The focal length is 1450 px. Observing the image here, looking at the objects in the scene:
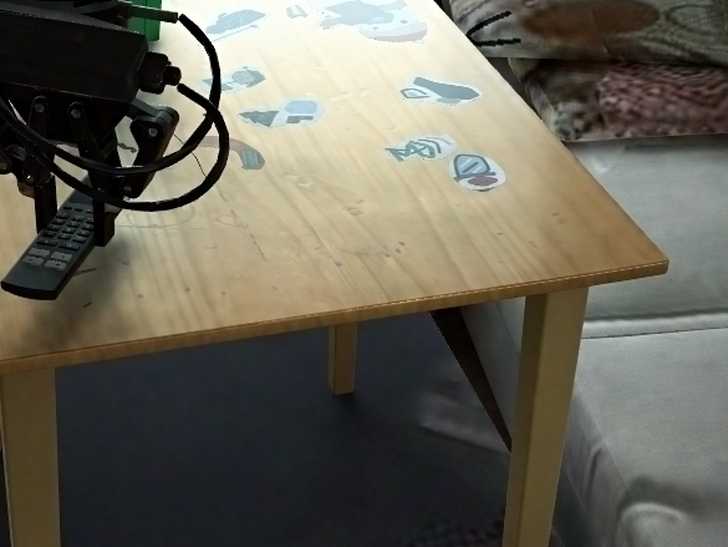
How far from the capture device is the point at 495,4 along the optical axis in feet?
7.68

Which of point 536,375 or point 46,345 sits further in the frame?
point 536,375

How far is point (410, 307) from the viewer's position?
0.96 metres

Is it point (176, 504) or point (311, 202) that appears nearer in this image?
point (311, 202)

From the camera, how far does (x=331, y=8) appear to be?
4.504 ft

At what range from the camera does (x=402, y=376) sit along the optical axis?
5.750 ft

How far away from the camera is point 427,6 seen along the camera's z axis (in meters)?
1.39

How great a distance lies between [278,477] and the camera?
158.8cm

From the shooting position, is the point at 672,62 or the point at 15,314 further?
the point at 672,62

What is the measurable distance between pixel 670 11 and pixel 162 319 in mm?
1599

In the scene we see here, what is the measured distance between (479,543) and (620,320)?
0.49m

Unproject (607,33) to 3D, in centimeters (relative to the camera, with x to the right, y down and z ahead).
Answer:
(39.2, -38.7, 232.6)

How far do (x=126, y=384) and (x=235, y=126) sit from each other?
636 millimetres

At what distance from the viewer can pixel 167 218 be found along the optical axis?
103.5cm

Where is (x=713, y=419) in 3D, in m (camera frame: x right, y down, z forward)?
(0.414, 0.172, 1.704)

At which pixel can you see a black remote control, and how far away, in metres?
[50, 253], 0.936 metres

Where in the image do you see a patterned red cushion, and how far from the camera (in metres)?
(701, 97), 2.278 metres

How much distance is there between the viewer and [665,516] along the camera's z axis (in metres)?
1.56

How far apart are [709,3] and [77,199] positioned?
5.278 feet
